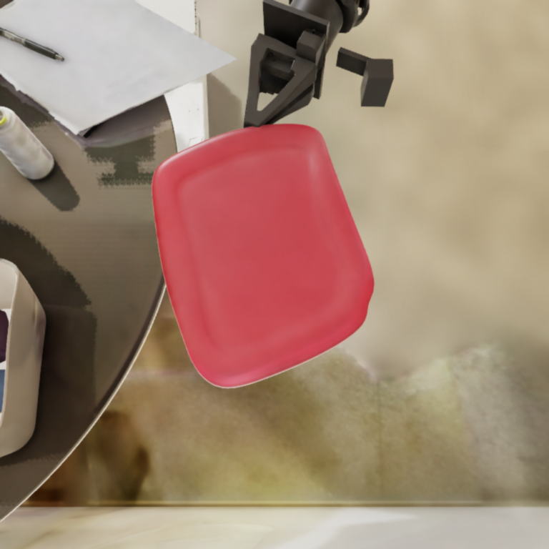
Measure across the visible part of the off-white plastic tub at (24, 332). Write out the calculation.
True span ≈ 19.0 cm
Edges: (22, 275), (22, 446)
Span in the image = 446 − 275 = 171 px
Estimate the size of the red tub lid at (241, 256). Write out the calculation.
True span ≈ 17.2 cm
Edges: (166, 285), (352, 215)
Span in the image = √((352 − 166)² + (285 − 215)²) = 199 px
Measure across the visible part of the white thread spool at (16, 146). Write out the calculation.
True span ≈ 4.2 cm
Edges: (6, 156), (32, 133)
Span in the image = √((32 − 6)² + (156 − 133)²) = 35 px
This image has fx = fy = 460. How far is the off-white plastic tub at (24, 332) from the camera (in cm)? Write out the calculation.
Depth = focal length × true span ÷ span in the image = 460 × 19.0 ÷ 171 = 51.1 cm
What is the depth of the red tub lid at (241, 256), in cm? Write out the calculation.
Depth = focal length × true span ÷ span in the image = 460 × 17.2 ÷ 199 = 39.8 cm
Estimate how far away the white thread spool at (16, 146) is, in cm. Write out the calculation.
Depth = focal length × true span ÷ span in the image = 460 × 4.2 ÷ 35 = 55.2 cm
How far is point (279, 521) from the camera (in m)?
1.090
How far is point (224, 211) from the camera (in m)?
0.414
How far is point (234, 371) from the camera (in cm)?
36.8
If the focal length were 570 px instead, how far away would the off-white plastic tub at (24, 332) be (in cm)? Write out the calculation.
Depth = focal length × true span ÷ span in the image = 570 × 19.0 ÷ 171 = 63.3 cm
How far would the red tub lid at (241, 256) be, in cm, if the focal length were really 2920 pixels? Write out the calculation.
Depth = focal length × true span ÷ span in the image = 2920 × 17.2 ÷ 199 = 252.4 cm
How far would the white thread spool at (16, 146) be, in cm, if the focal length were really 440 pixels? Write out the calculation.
Depth = focal length × true span ÷ span in the image = 440 × 4.2 ÷ 35 = 52.8 cm
